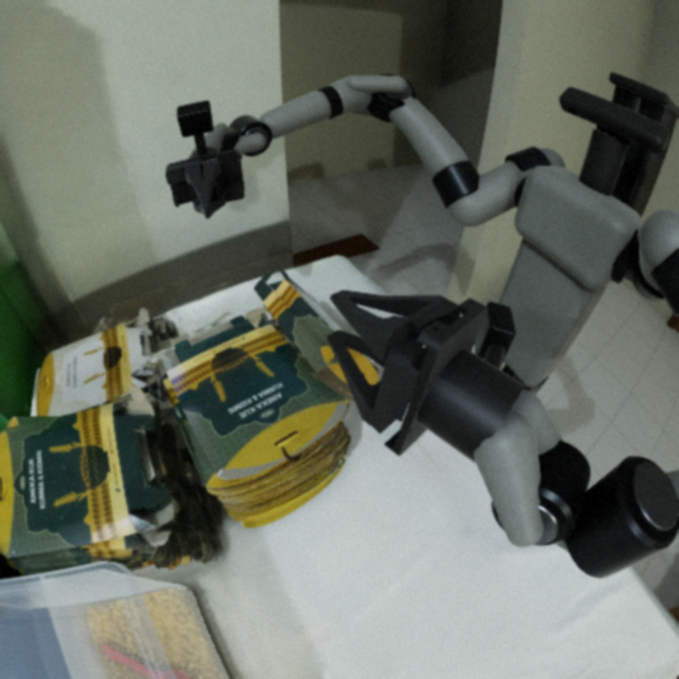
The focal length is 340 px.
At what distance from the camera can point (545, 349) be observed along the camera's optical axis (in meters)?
0.545

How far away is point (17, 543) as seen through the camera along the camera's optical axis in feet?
0.589

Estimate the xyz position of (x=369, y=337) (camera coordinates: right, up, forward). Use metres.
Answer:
(0.018, 0.001, 0.199)

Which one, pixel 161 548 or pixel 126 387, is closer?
pixel 161 548

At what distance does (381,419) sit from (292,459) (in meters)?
0.122

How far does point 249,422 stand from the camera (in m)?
0.326

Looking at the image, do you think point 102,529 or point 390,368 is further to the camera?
point 102,529

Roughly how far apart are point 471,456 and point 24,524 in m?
0.412

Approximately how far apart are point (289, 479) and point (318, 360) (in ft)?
0.435

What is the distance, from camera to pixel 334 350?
256 millimetres

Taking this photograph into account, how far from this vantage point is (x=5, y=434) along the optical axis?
24.6 cm

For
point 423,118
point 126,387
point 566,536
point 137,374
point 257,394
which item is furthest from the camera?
point 423,118

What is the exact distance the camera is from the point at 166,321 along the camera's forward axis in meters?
0.557

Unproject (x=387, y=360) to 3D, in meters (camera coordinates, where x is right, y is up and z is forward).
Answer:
(0.027, -0.012, 0.188)

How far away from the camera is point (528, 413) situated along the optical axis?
17.1cm

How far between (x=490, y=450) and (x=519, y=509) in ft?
0.132

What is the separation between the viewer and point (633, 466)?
0.437 feet

